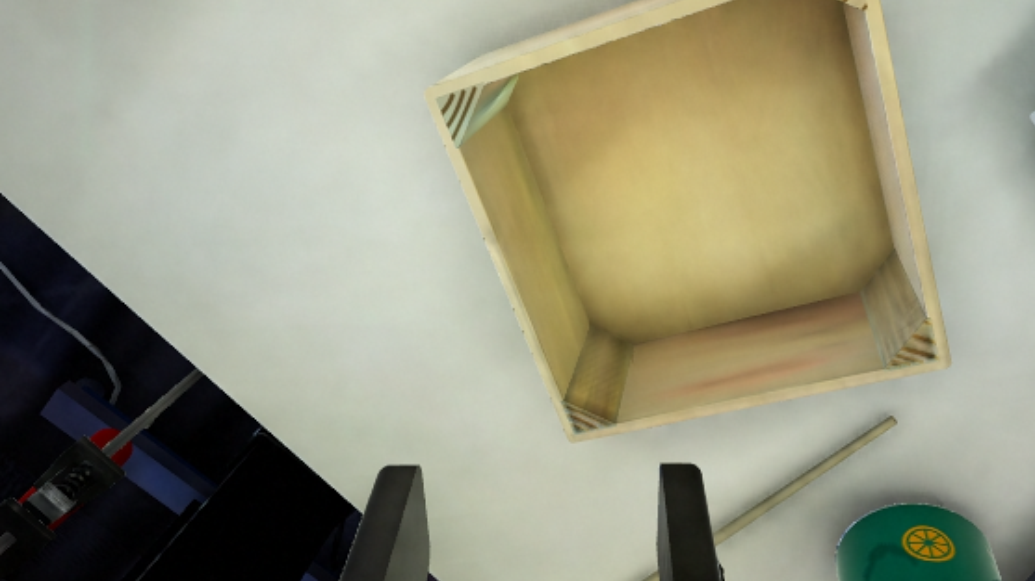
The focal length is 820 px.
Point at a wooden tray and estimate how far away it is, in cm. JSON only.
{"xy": [627, 210], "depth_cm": 31.4}
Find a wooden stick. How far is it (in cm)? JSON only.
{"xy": [757, 513], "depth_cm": 36.3}
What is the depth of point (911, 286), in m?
0.27
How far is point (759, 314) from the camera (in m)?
0.32
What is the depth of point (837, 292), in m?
0.32
